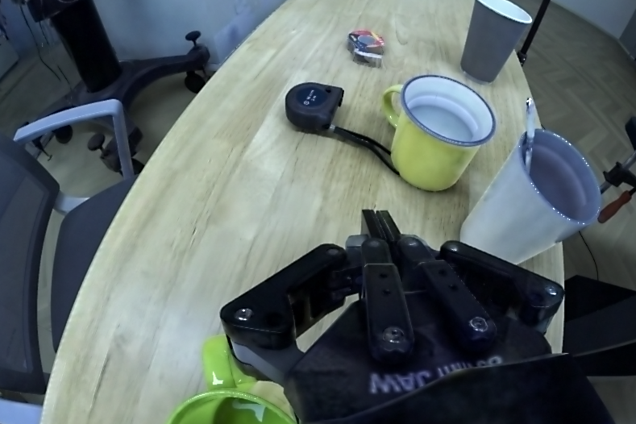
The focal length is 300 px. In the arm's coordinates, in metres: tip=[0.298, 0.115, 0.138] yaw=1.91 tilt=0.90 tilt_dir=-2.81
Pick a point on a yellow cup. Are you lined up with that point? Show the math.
Yellow cup: pixel (422, 145)
Going straight down, the gripper lands at: (354, 274)
Error right in the picture ≈ 0.061 m
Error up in the picture ≈ 0.096 m
Picture right, in the arm's axes = (cos(yaw), sin(yaw)) = (cos(1.91), sin(1.91)) = (-0.333, 0.943)
Picture up, in the arm's axes = (-sin(yaw), cos(yaw)) = (-0.943, -0.333)
Move = error right * picture right + error up * picture up = 0.061 * (-0.333, 0.943) + 0.096 * (-0.943, -0.333) = (-0.111, 0.026) m
Goal = tip + move = (0.298, 0.115) + (-0.111, 0.026) = (0.187, 0.141) m
Length of the move = sqrt((-0.111)^2 + 0.026^2) = 0.114 m
Lined up (within 0.02 m)? 0.114 >= 0.02, so no
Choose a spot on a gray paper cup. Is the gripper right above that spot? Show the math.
Gray paper cup: pixel (495, 33)
Going straight down, the gripper lands at: (354, 274)
Error right in the picture ≈ 0.216 m
Error up in the picture ≈ 0.288 m
Picture right, in the arm's axes = (cos(yaw), sin(yaw)) = (cos(1.91), sin(1.91)) = (-0.333, 0.943)
Picture up, in the arm's axes = (-sin(yaw), cos(yaw)) = (-0.943, -0.333)
Move = error right * picture right + error up * picture up = 0.216 * (-0.333, 0.943) + 0.288 * (-0.943, -0.333) = (-0.344, 0.108) m
Goal = tip + move = (0.298, 0.115) + (-0.344, 0.108) = (-0.046, 0.223) m
Length of the move = sqrt((-0.344)^2 + 0.108^2) = 0.361 m
Lined up (within 0.02 m)? 0.361 >= 0.02, so no
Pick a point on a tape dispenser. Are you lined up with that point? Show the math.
Tape dispenser: pixel (363, 52)
Going straight down, the gripper lands at: (354, 274)
Error right in the picture ≈ 0.039 m
Error up in the picture ≈ 0.321 m
Picture right, in the arm's axes = (cos(yaw), sin(yaw)) = (cos(1.91), sin(1.91)) = (-0.333, 0.943)
Picture up, in the arm's axes = (-sin(yaw), cos(yaw)) = (-0.943, -0.333)
Move = error right * picture right + error up * picture up = 0.039 * (-0.333, 0.943) + 0.321 * (-0.943, -0.333) = (-0.316, -0.070) m
Goal = tip + move = (0.298, 0.115) + (-0.316, -0.070) = (-0.018, 0.045) m
Length of the move = sqrt((-0.316)^2 + (-0.070)^2) = 0.324 m
Lined up (within 0.02 m)? 0.324 >= 0.02, so no
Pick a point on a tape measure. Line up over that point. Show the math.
Tape measure: pixel (304, 97)
Going straight down, the gripper lands at: (354, 274)
Error right in the picture ≈ -0.046 m
Error up in the picture ≈ 0.192 m
Picture right, in the arm's axes = (cos(yaw), sin(yaw)) = (cos(1.91), sin(1.91)) = (-0.333, 0.943)
Picture up, in the arm's axes = (-sin(yaw), cos(yaw)) = (-0.943, -0.333)
Move = error right * picture right + error up * picture up = -0.046 * (-0.333, 0.943) + 0.192 * (-0.943, -0.333) = (-0.166, -0.107) m
Goal = tip + move = (0.298, 0.115) + (-0.166, -0.107) = (0.132, 0.008) m
Length of the move = sqrt((-0.166)^2 + (-0.107)^2) = 0.197 m
Already lined up (within 0.02 m)? 0.197 >= 0.02, so no
